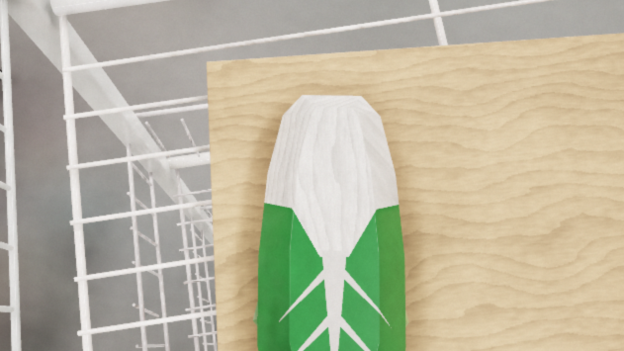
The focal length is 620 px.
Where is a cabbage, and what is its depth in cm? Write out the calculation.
Location: (339, 161)
Opposite edges: (260, 240), (402, 240)
Apparent span = 402 − 260 = 142 px
Actual span ≈ 4.9 cm
Depth = focal length × actual span / apparent span = 620 × 4.9 / 142 = 21.4 cm
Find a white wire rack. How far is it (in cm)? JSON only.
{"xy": [65, 44], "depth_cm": 27.4}
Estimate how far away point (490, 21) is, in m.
1.22
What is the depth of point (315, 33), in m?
0.27
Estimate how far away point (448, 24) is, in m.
1.22
